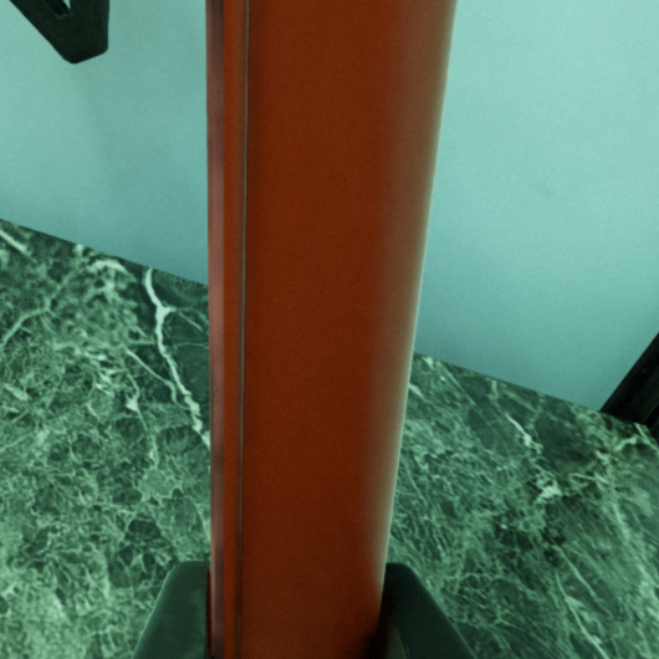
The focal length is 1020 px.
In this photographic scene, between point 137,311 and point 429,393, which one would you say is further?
point 429,393

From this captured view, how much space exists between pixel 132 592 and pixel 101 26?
20.3 centimetres

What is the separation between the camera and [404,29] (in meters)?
0.054

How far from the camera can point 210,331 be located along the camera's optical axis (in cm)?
6.3

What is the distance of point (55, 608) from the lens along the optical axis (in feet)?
1.158

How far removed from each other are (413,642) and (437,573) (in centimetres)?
39.9

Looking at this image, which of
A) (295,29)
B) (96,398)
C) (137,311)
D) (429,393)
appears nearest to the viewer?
(295,29)

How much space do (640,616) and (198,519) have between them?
0.232 m

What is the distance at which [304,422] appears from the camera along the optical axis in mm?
69

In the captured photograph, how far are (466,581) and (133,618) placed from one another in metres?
0.172

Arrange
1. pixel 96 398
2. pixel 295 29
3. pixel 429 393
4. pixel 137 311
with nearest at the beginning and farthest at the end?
pixel 295 29, pixel 96 398, pixel 137 311, pixel 429 393

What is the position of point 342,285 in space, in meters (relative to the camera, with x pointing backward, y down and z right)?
(-0.063, -0.003, 0.001)

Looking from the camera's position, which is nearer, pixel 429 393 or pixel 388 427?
pixel 388 427

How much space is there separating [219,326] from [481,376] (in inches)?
23.46

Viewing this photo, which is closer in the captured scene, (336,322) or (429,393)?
(336,322)

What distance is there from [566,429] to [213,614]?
1.920ft

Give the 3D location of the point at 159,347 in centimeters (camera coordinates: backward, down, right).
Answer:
(-51.2, 0.9, -8.6)

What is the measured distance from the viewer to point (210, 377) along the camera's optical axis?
65 millimetres

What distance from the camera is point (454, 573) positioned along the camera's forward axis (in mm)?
476

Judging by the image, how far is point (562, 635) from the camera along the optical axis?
1.561 feet

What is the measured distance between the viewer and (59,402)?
1.449ft

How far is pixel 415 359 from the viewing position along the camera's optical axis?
0.627 metres

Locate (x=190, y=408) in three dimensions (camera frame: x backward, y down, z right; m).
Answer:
(-0.483, 0.038, -0.066)
